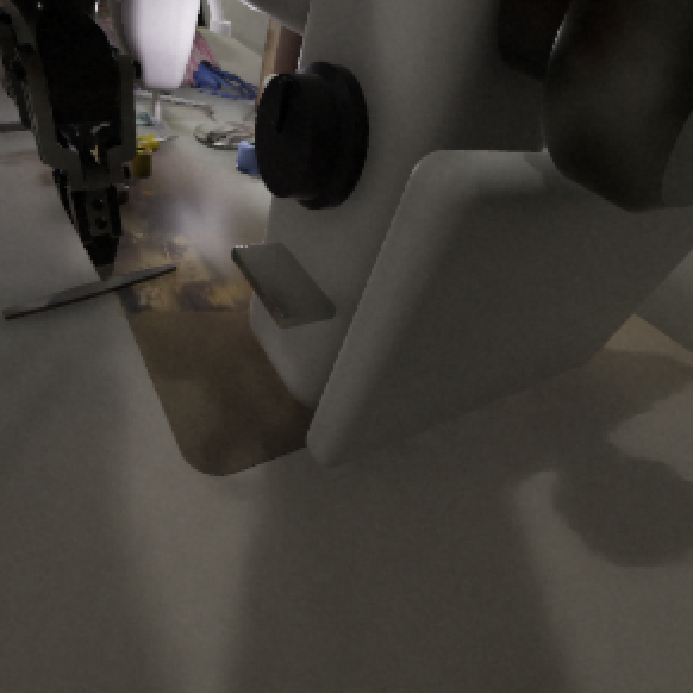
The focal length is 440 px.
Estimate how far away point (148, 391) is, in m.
0.223
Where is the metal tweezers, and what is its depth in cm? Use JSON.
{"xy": [65, 298], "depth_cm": 25.3}
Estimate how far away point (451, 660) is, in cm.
16.4
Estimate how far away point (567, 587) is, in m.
0.195
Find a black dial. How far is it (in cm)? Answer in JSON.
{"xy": [320, 125], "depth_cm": 14.6}
